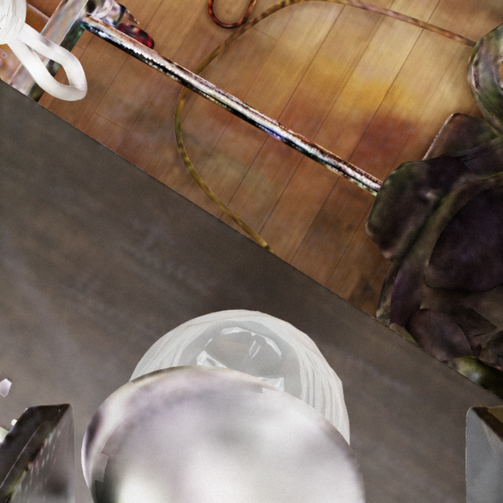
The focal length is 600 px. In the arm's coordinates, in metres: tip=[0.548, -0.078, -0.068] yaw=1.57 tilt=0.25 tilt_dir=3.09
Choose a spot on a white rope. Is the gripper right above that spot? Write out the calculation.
White rope: pixel (11, 10)
Spot straight below the gripper: (269, 435)
Offset right in the picture ~ -0.052 m
Offset up in the picture ~ 0.085 m
Picture right, in the arm's axes = (cos(yaw), sin(yaw)) = (cos(1.57), sin(1.57)) = (0.001, 1.000)
Picture up, in the arm's axes = (-sin(yaw), cos(yaw)) = (-1.000, 0.001)
Move = offset right * picture right + offset up * picture up = -0.052 * (0.001, 1.000) + 0.085 * (-1.000, 0.001) = (-0.085, -0.052) m
New position = tip + move = (0.548, -0.078) + (-0.085, -0.052) = (0.463, -0.130) m
Distance to move = sqrt((-0.085)**2 + (-0.052)**2) = 0.100 m
Lined up (within 0.02 m)? 0.100 >= 0.02, so no
